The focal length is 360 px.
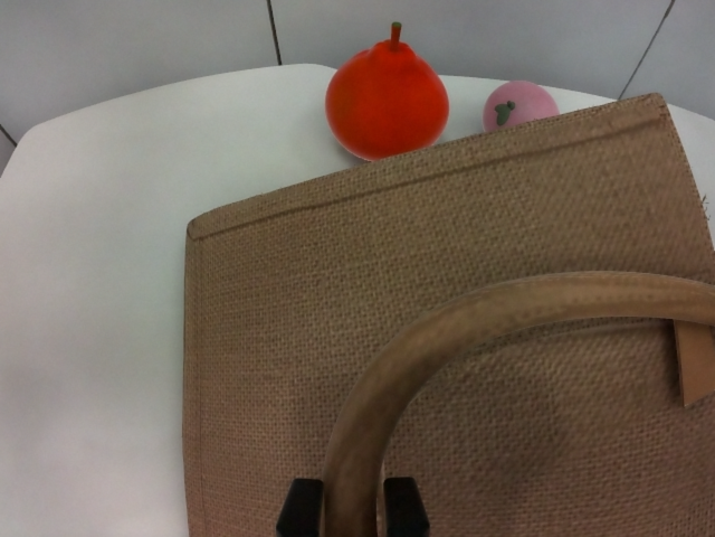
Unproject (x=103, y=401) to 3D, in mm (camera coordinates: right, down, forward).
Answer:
(-167, 87, 183)

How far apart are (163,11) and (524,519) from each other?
424mm

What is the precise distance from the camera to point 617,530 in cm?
8.0

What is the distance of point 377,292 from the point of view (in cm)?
14.4

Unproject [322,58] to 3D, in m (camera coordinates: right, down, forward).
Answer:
(-0.034, -0.205, 0.309)

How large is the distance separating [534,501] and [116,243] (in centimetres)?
29.9

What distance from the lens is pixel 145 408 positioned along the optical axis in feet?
0.600

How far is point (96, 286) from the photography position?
21.6cm

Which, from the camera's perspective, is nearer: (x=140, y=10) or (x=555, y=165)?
(x=555, y=165)

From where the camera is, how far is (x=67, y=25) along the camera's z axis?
0.689 ft

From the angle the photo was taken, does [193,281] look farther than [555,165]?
Yes

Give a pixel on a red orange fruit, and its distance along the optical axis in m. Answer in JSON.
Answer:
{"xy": [406, 109], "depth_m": 0.199}

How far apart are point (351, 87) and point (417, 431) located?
0.624 ft

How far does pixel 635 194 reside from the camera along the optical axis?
108 millimetres

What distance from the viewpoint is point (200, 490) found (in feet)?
0.481

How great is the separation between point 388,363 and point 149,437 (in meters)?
0.187

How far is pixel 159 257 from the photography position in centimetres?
22.5

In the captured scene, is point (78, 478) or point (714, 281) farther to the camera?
point (78, 478)
